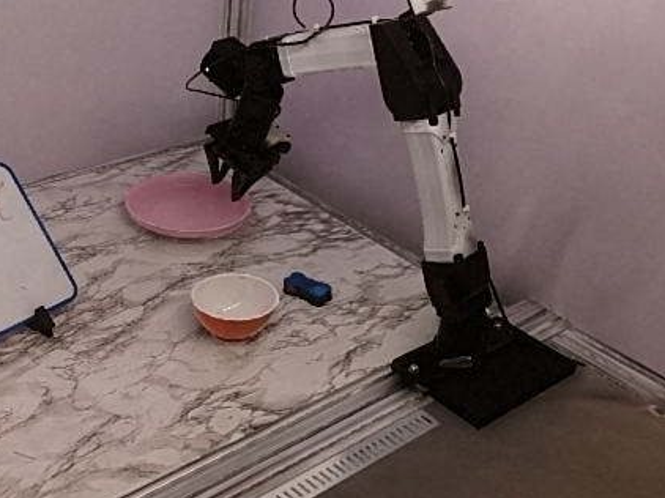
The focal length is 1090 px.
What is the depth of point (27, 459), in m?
1.22
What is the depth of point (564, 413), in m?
1.45
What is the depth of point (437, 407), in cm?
142.2
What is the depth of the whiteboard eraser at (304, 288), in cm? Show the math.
Physical span ≈ 7.6 cm
Edge pixels: (283, 279), (331, 299)
Span in pixels = √((331 - 283)² + (299 - 279)²) = 52 px
Depth = focal length × physical span / span in pixels = 1090 × 7.6 / 52 = 159.3 cm
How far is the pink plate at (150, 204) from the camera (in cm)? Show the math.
Physical span ≈ 19.8 cm
Edge pixels: (124, 206), (251, 206)
Span in pixels = 251 - 124 = 127 px
Depth = focal length × physical span / span in pixels = 1090 × 19.8 / 127 = 169.9 cm
